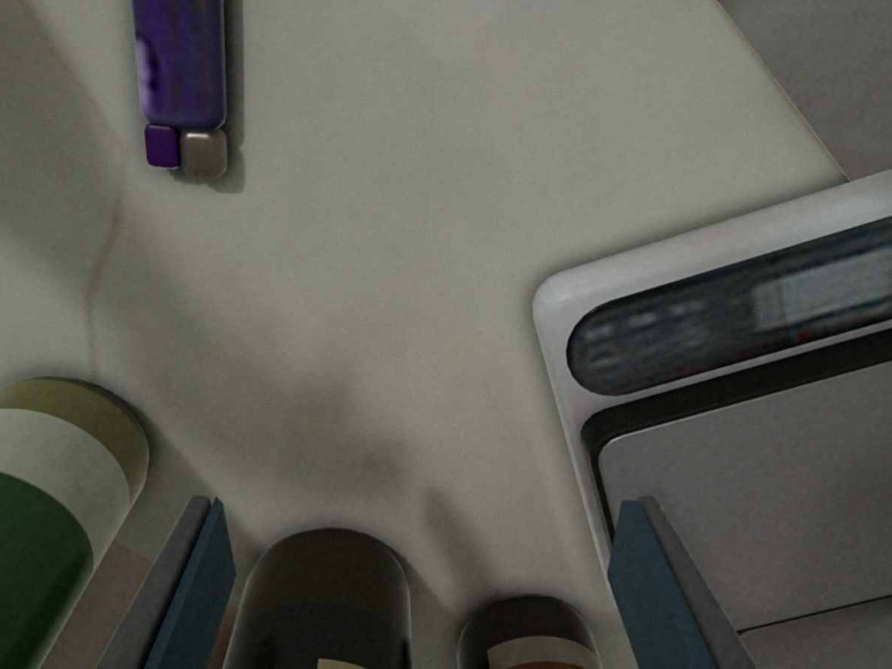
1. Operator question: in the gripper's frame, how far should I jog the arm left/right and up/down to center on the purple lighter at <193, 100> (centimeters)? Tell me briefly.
The gripper should go 6.5cm left and 7.5cm up.
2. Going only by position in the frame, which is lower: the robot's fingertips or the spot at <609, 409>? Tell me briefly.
In the frame, the robot's fingertips appear lower than the spot at <609, 409>.
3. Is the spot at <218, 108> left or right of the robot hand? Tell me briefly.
The spot at <218, 108> is positioned to the gripper's left.
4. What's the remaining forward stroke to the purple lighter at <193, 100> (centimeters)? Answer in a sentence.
The purple lighter at <193, 100> lies ahead of the gripper tips, along the gripper axis, by 8.9cm.
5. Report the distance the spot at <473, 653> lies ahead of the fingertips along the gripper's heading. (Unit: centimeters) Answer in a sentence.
The approach depth from the fingertips to the spot at <473, 653> is about 7.8cm.
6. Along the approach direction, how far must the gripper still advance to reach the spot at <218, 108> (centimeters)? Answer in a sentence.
The approach depth from the fingertips to the spot at <218, 108> is about 9.1cm.
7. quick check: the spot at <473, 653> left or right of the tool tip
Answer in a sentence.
To reach the spot at <473, 653>, the hand has to go right.
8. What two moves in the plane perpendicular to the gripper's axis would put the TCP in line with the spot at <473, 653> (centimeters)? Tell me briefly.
It's 2.4cm right and 15.2cm down.
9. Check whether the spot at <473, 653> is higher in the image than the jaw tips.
No.
